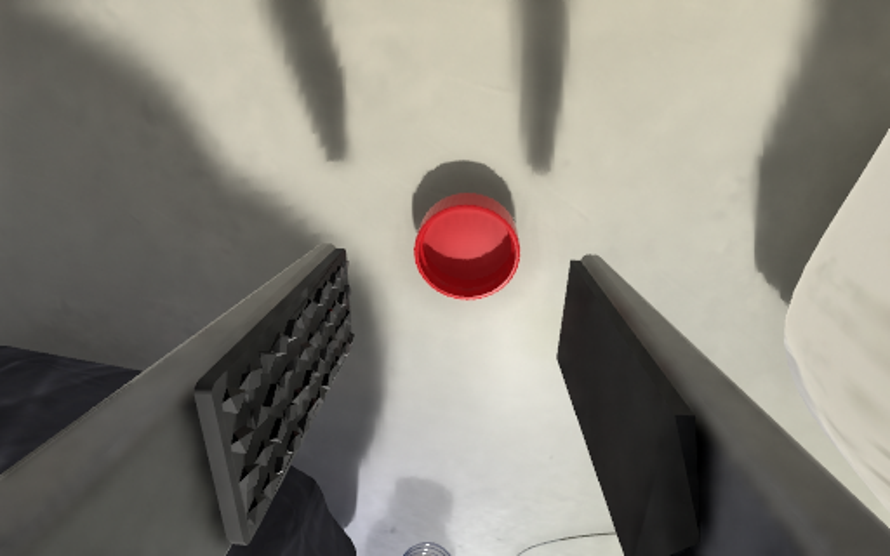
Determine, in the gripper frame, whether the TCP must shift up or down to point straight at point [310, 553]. down
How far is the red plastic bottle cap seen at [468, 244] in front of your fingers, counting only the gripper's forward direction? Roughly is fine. roughly 4 centimeters
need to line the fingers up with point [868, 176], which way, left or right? right
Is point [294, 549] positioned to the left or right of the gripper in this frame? left
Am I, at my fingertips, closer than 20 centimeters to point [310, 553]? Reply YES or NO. YES
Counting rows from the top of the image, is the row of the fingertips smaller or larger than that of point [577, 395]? smaller
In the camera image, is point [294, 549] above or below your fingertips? below
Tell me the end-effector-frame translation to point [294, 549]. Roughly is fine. 6 centimeters left, then 11 centimeters down, then 1 centimeter forward
